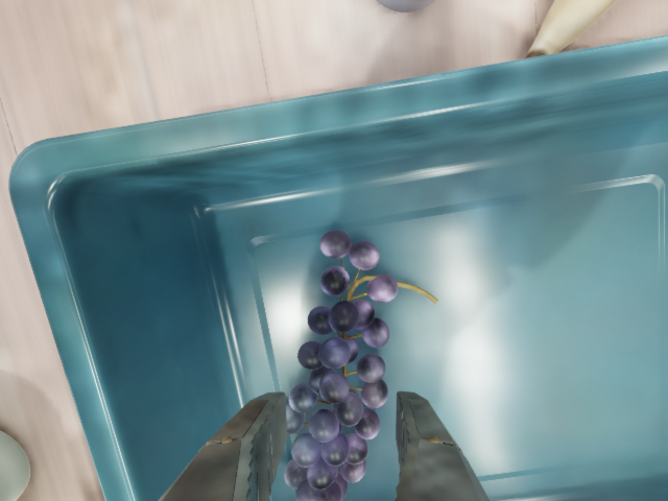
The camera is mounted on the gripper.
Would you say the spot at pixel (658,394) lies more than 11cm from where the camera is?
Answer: Yes
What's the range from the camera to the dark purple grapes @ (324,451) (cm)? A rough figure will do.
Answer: 17cm
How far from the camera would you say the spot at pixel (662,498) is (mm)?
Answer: 182mm
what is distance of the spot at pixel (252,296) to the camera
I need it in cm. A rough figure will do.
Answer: 19cm
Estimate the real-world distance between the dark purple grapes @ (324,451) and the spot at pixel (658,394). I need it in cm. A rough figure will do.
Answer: 21cm
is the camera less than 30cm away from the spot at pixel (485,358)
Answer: Yes
